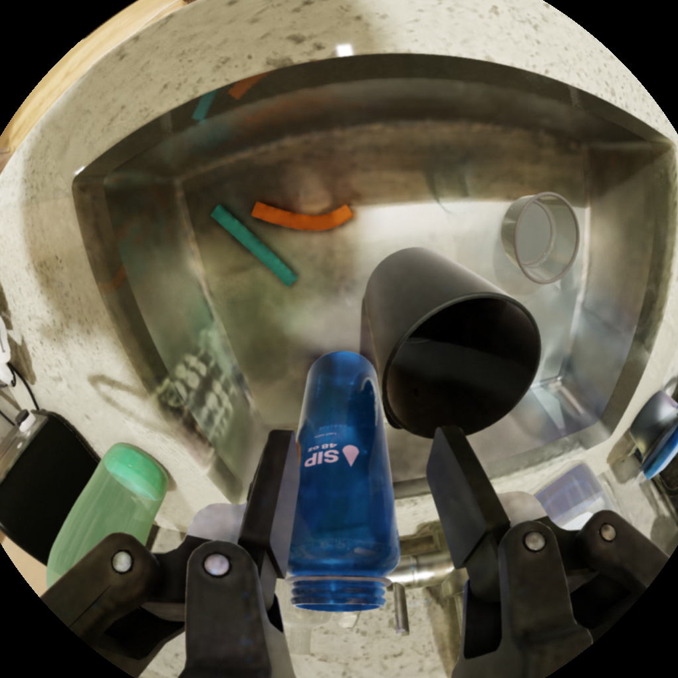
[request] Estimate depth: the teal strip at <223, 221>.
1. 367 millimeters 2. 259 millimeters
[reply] 2. 259 millimeters
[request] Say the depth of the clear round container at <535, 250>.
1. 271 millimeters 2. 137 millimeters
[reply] 1. 271 millimeters
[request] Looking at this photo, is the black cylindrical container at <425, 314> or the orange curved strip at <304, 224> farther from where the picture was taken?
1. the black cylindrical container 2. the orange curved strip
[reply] 2. the orange curved strip
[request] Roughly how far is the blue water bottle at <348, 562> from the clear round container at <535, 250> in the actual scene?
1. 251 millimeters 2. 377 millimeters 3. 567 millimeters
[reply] 2. 377 millimeters
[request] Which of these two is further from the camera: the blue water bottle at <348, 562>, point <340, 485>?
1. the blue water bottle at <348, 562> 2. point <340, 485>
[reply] 2. point <340, 485>
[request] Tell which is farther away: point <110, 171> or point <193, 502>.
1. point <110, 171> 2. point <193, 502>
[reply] 2. point <193, 502>
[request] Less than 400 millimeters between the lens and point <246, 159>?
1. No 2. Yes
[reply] 2. Yes
